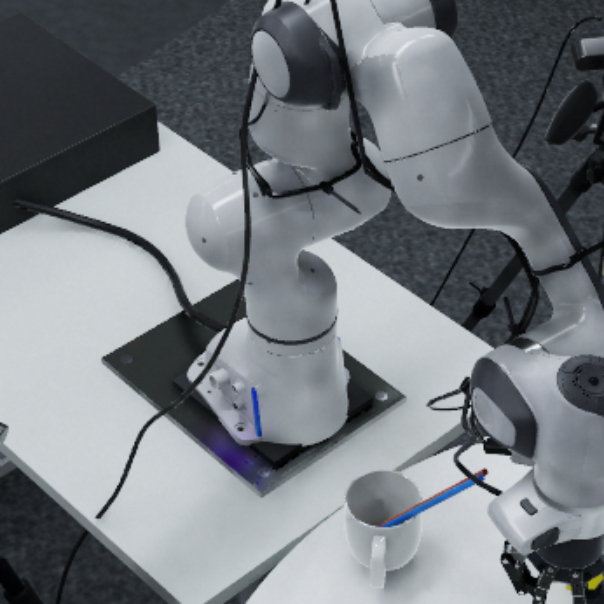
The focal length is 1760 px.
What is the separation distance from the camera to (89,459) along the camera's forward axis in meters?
2.227

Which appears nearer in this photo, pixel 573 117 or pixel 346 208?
pixel 346 208

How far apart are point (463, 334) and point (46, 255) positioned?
61.2 cm

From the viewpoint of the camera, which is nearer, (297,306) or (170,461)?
(297,306)

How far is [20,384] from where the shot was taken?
7.651 feet

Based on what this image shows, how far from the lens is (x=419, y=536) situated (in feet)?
6.739

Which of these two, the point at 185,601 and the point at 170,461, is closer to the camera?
the point at 185,601

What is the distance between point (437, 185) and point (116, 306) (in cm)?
87.6

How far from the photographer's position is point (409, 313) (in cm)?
242.5

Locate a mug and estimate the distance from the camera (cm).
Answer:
(374, 500), 209.4 cm

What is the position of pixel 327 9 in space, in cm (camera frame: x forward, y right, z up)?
(171.0, 2.5, 28.2)

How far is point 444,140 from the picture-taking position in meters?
1.660

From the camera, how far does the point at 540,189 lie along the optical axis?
5.683 feet

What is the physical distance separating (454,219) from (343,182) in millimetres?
312

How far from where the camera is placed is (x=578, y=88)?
2.327m

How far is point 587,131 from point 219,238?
27.30 inches

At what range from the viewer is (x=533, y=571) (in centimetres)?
207.5

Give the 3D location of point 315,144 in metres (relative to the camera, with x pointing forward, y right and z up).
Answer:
(1.909, 0.014, 0.171)
